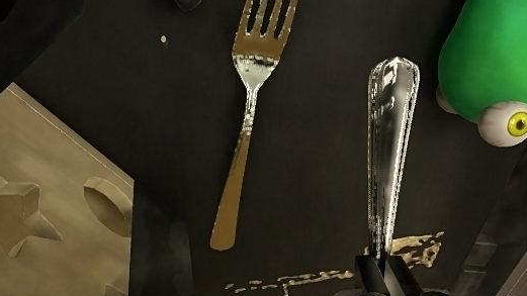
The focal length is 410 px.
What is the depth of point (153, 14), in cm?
18.5
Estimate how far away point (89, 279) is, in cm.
15.5
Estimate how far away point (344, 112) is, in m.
0.24
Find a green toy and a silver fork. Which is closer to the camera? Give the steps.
Green toy: at (501, 54), depth: about 18.7 cm
Silver fork: at (400, 99), depth: about 13.7 cm
Compare the depths: 13.7 < 18.7
Closer: silver fork
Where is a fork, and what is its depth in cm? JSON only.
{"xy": [258, 64], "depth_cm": 21.0}
